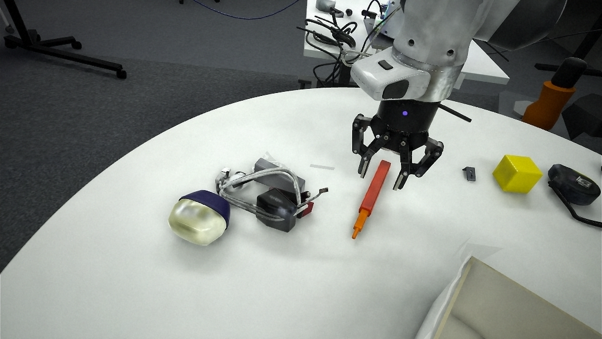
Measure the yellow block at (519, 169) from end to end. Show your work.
Real size ≈ 8.1 cm
Endpoints: (502, 190), (530, 157)
Size in pixels = √((530 − 502)² + (190 − 157)²) = 43 px
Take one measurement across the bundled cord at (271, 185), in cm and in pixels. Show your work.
Real size ≈ 8.2 cm
Endpoints: (256, 217), (280, 167)
Size in pixels = √((280 − 256)² + (217 − 167)²) = 55 px
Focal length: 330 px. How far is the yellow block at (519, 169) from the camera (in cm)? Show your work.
Depth = focal length × real size / size in pixels = 330 × 8.1 / 43 = 62.2 cm
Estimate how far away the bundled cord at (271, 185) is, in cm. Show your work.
Depth = focal length × real size / size in pixels = 330 × 8.2 / 55 = 49.2 cm
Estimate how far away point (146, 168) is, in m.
0.54
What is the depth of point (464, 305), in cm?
39.2
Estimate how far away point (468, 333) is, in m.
0.40
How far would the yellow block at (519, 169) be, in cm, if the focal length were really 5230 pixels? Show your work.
Depth = focal length × real size / size in pixels = 5230 × 8.1 / 43 = 985.2 cm
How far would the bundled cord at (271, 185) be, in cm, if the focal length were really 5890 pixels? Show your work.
Depth = focal length × real size / size in pixels = 5890 × 8.2 / 55 = 878.1 cm
